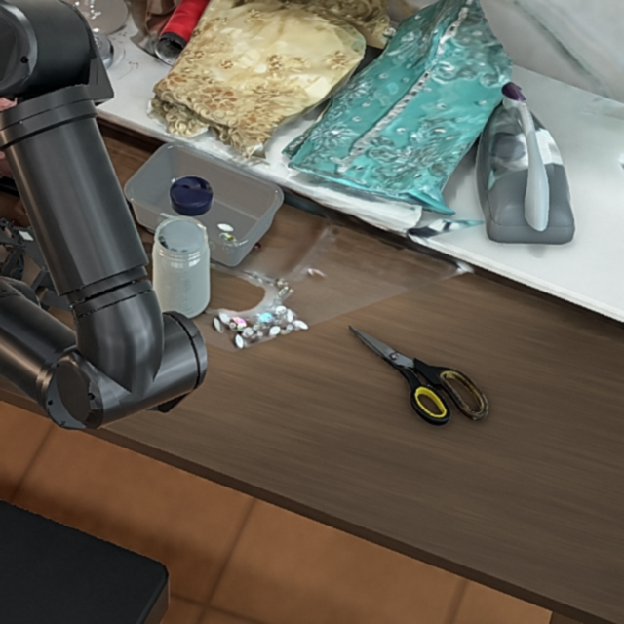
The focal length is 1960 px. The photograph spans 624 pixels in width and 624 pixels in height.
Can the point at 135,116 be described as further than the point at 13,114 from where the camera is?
Yes

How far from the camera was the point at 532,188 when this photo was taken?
225.8cm

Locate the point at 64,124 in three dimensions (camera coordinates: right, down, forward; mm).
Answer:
(-211, -160, 1671)

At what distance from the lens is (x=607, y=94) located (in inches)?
98.98

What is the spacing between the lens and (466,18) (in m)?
2.428

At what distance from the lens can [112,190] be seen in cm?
168.8

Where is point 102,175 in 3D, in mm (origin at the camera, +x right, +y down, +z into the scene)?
(-180, -117, 1683)

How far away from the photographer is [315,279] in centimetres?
232.2

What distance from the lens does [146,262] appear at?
1.702 meters

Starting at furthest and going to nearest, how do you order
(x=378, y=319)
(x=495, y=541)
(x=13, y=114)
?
(x=378, y=319)
(x=495, y=541)
(x=13, y=114)

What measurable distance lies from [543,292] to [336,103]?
1.144 ft

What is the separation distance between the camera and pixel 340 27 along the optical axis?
2.486 meters

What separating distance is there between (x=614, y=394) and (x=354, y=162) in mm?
412

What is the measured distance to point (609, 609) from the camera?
6.672ft

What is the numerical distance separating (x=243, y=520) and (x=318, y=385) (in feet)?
2.599

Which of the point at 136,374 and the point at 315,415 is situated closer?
the point at 136,374

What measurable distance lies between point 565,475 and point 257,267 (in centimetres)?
45.2
